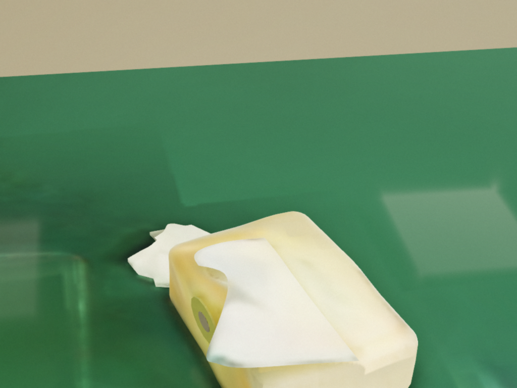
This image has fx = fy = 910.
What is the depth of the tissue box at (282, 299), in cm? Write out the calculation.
Actual span ~ 13.7 cm
Edge pixels: (170, 299), (384, 299)
Span in pixels = 384 - 170 = 214 px
Distance = focal length * actual span / span in pixels = 910 * 13.7 / 214 = 58.3 cm
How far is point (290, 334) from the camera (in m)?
0.507
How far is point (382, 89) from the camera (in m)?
0.871
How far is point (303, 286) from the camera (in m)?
0.552
